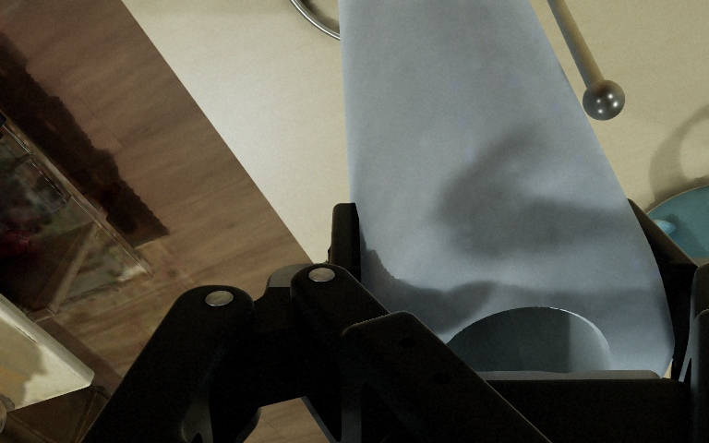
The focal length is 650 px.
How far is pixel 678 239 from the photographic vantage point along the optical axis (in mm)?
446

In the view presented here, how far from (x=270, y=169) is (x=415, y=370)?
0.391m

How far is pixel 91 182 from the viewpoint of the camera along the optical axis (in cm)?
141.7

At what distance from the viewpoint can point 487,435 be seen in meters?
0.078

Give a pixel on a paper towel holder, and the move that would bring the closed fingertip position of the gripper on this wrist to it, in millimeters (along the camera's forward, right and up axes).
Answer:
(600,102), offset (-14, 28, 30)

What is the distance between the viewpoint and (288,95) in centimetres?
43.0

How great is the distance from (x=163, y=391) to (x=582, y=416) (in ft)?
0.194

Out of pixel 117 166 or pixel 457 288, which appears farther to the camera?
pixel 117 166

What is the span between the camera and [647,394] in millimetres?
95

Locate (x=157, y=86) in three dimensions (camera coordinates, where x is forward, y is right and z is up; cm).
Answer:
(125.9, -38.2, 26.2)

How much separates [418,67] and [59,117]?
1321 mm

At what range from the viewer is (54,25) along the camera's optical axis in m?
1.187

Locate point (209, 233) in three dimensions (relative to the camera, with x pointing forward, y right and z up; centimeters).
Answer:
(150.0, -33.6, -2.9)

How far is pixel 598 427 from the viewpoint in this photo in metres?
0.088

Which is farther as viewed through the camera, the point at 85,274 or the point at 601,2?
the point at 85,274

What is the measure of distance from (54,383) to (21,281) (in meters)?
0.209

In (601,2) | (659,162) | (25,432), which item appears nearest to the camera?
(601,2)

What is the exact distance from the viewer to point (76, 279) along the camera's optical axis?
4.661 feet
